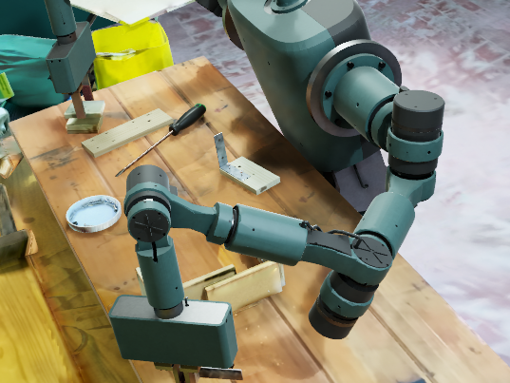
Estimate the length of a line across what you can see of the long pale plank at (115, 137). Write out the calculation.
Real size ≈ 18.1 cm
Edges: (86, 150), (167, 115)
Size in pixels = √((167 - 86)² + (150 - 115)²) = 88 px
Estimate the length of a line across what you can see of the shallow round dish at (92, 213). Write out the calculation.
Real size ≈ 9.9 cm
Edges: (66, 219), (120, 208)
Size in pixels = √((120 - 66)² + (219 - 208)²) = 55 px
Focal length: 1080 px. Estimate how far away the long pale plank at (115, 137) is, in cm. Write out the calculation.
Distance from the camera = focal length · real size / size in pixels = 1080 · 18.1 / 88 = 222.1 cm
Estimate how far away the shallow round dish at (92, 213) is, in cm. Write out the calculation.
Distance from the camera = focal length · real size / size in pixels = 1080 · 9.9 / 55 = 194.4 cm
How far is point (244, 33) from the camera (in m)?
1.92
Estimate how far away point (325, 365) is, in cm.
150.6
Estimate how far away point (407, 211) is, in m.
1.54
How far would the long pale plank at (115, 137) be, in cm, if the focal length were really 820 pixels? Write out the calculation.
Distance from the camera = focal length · real size / size in pixels = 820 · 18.1 / 88 = 168.7 cm
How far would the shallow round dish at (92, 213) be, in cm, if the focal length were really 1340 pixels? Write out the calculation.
Distance from the camera = focal length · real size / size in pixels = 1340 · 9.9 / 55 = 241.2 cm
